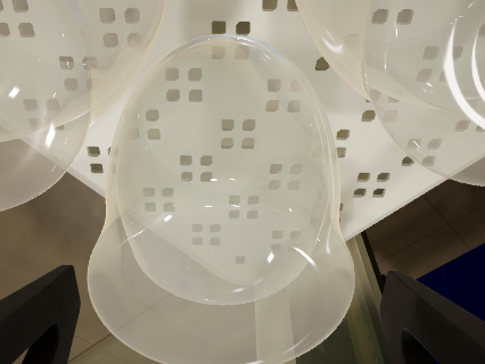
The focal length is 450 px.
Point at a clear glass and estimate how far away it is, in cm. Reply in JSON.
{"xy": [182, 205], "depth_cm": 8.6}
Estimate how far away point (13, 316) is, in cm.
8.4
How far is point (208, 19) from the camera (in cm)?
14.7
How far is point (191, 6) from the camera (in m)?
0.145
